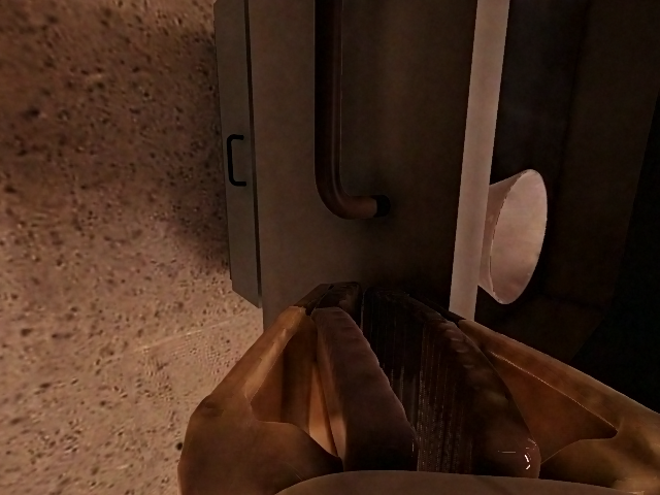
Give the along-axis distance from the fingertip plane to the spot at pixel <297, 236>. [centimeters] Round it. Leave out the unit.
5
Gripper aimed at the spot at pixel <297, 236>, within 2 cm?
Nope.
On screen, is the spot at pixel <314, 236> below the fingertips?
Nope.
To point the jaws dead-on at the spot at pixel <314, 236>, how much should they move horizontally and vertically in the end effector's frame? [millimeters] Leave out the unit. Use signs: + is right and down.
[-21, -23]
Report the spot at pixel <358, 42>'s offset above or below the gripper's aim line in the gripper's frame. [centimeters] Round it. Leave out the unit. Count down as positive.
-10
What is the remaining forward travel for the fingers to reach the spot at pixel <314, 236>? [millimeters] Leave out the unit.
34
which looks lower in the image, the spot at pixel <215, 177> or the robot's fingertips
The robot's fingertips.
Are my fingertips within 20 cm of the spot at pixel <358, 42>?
Yep.
